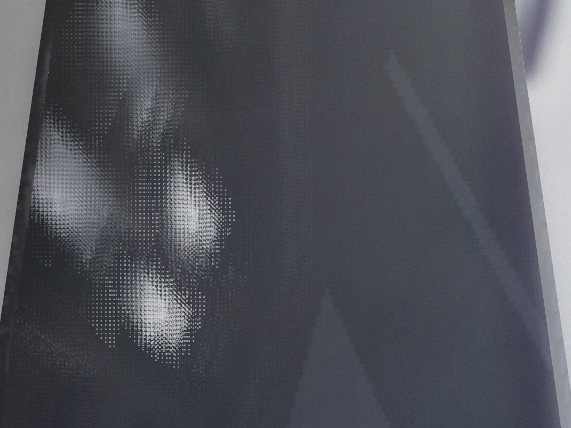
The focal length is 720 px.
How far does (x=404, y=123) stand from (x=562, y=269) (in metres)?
0.073

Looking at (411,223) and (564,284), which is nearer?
(411,223)

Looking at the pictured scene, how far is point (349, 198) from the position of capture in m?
0.113

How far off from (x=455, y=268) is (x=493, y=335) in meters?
0.011

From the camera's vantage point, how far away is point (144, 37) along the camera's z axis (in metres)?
0.124

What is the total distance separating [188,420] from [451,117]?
63 millimetres

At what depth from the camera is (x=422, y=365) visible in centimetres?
10.4

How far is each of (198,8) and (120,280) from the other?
0.164ft

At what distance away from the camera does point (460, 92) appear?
120 mm

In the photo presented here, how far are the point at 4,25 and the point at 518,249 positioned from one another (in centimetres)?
14.3

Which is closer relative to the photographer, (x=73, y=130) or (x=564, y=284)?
(x=73, y=130)

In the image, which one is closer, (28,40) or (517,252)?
(517,252)

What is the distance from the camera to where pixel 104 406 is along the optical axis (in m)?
0.101

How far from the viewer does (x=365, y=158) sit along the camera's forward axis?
116 millimetres

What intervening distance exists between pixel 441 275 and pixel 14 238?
6.5 centimetres

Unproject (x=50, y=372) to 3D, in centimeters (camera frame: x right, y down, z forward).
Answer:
(-3.4, 2.3, 10.3)

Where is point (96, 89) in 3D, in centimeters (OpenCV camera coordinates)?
(-3.1, -2.1, 12.0)

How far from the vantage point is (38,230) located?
0.111 meters

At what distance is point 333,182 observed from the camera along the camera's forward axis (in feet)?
0.374

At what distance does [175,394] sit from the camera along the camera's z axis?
0.102 metres

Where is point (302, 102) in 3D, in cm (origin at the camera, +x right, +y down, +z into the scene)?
(0.3, -1.8, 11.9)
